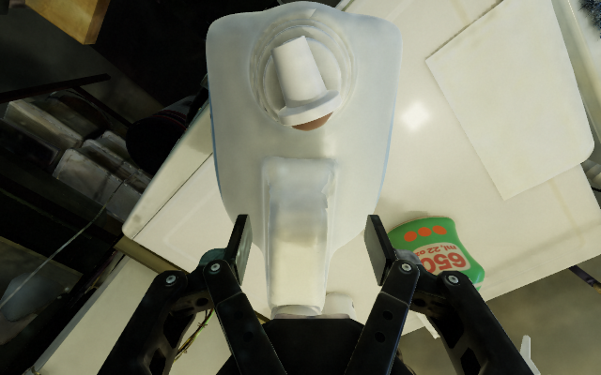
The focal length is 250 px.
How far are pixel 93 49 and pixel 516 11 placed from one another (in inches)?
65.48

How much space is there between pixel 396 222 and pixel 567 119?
0.278 meters

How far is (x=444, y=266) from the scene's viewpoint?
37.1 cm

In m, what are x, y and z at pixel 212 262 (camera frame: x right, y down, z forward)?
(-0.041, 0.035, 0.118)

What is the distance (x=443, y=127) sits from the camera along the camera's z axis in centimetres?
36.8

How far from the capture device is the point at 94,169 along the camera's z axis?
95.0 centimetres

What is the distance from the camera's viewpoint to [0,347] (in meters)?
0.812

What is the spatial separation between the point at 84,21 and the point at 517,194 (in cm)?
82.0

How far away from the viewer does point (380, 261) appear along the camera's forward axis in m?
0.131

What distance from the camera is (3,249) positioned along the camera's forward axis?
63.3cm

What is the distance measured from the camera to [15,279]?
65.3 cm

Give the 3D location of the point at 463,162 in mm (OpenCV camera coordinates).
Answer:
(257, -39, 397)

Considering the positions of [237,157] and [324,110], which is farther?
[237,157]

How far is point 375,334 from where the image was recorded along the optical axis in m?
0.087

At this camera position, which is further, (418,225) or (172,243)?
(172,243)

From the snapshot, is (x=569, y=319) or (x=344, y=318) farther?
(x=569, y=319)

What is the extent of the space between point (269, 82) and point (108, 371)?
12.7 centimetres
